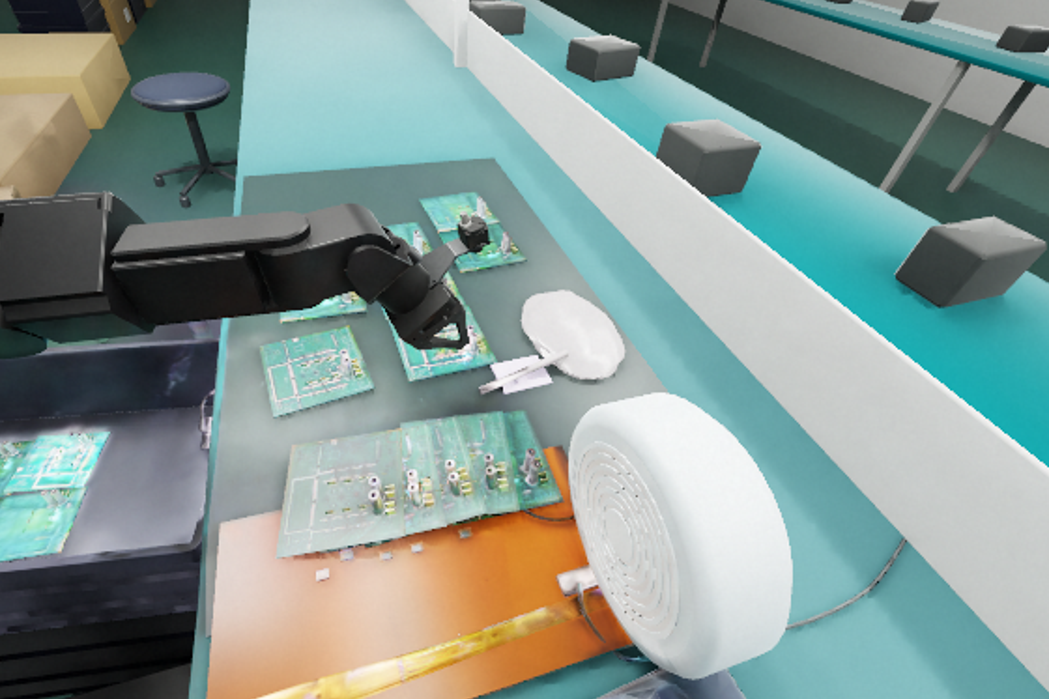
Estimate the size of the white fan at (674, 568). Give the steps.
Actual size ≈ 19.0 cm
Edges: (664, 668), (693, 404)
Apparent size = √((693 − 664)² + (668 − 404)²) = 266 px
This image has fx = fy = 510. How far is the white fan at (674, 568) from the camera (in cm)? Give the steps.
Depth = focal length × actual size / apparent size = 510 × 19.0 / 266 = 36.4 cm
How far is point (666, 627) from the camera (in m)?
0.357
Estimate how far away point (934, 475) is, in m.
0.507
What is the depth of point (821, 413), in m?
0.618
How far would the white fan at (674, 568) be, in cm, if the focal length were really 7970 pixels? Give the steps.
Depth = focal length × actual size / apparent size = 7970 × 19.0 / 266 = 569.3 cm
